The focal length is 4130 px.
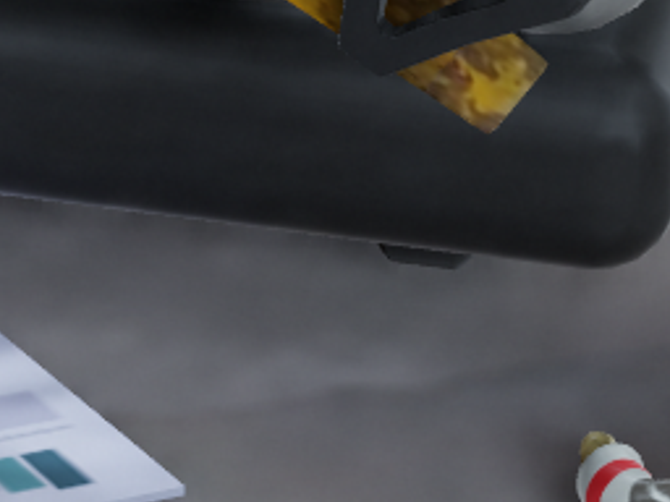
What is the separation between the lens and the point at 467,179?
1206mm

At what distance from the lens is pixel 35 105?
4.014ft

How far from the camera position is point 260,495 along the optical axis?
1174 mm

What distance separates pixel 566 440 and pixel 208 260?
0.154 m

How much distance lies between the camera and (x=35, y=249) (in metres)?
1.309

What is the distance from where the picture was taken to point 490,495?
1.181 m

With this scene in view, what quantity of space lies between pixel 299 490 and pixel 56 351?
108mm

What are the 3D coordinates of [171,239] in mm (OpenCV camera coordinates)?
(-52, -4, 1321)

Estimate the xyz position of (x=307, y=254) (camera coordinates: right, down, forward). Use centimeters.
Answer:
(-0.9, 0.1, 131.5)

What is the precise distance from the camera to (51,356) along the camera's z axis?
1.244 meters

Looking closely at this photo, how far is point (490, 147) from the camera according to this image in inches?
47.25

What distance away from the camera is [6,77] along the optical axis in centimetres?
122.2

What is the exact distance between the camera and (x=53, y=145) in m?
1.228

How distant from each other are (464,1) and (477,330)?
0.828 ft

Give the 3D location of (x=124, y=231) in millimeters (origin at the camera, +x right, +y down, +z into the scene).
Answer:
(-68, -6, 1324)
